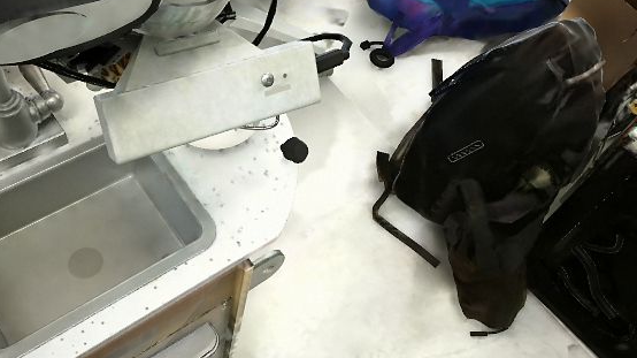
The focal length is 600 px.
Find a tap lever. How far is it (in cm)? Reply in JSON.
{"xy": [51, 99], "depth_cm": 63.4}
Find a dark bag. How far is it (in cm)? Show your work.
Pixel: (476, 241)
Endpoints: (445, 219), (530, 252)
Size in the image = sqrt((530 - 445)^2 + (252 - 219)^2) = 91 px
True size: about 17.6 cm
Distance from the camera = focal length * true size / size in the image = 600 * 17.6 / 91 = 116.0 cm
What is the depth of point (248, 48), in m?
0.344
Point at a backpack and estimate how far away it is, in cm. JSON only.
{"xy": [553, 93], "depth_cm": 109.2}
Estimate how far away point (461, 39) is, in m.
1.724
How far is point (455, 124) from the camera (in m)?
1.120
